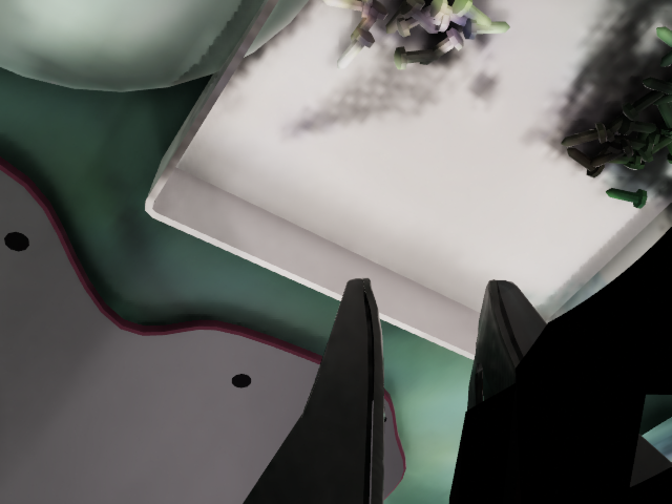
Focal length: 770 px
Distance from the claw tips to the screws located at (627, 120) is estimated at 8.0 centimetres.
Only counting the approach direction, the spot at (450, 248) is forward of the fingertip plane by 5.8 centimetres.
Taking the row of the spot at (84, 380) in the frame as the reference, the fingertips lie above it.
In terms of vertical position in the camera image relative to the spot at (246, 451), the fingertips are further up.
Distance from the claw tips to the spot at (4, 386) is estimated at 13.0 centimetres.
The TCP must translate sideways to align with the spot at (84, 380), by 7.9 centimetres left.
